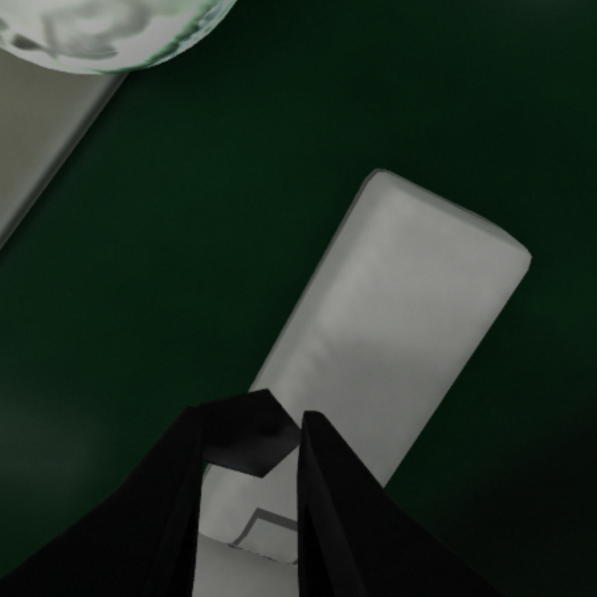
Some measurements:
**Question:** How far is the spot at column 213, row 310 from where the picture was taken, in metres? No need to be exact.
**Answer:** I'd estimate 0.20 metres.

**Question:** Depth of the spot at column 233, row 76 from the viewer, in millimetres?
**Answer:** Around 167 millimetres.

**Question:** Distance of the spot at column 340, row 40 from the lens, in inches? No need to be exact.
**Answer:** 6 inches, roughly.

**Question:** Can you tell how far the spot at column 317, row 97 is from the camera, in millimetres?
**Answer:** Somewhere near 171 millimetres.

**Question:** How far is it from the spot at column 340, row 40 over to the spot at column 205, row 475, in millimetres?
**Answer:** Roughly 123 millimetres.

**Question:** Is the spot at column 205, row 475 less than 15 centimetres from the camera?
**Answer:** No

